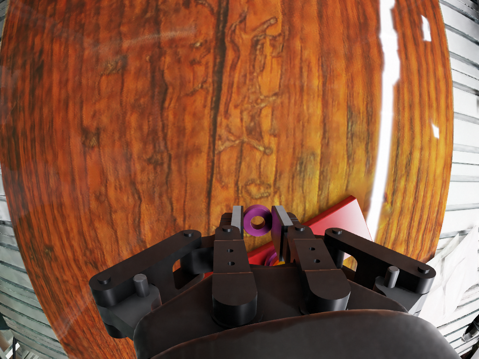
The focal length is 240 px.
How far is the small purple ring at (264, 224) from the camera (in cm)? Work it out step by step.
Real size ≈ 2.1 cm
Opposite edges: (257, 204), (257, 236)
Apparent size = 236 - 204 = 32 px
Depth = focal length * real size / apparent size = 240 * 2.1 / 32 = 15.8 cm
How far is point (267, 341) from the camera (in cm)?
2.5
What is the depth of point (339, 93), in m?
0.213
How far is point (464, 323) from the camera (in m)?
0.289
